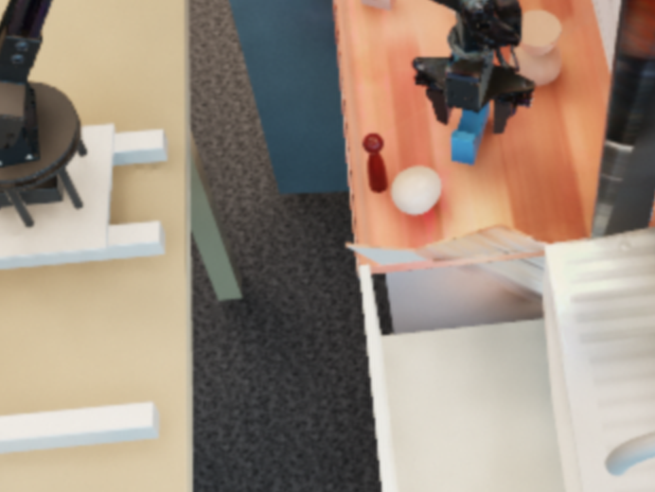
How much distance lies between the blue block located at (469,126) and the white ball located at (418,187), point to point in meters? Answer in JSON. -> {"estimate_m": 0.086}
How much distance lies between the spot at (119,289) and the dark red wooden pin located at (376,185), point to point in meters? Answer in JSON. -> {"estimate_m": 0.223}
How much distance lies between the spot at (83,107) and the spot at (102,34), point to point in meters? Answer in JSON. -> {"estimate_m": 0.079}
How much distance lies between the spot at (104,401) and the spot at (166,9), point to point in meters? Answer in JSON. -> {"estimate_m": 0.379}
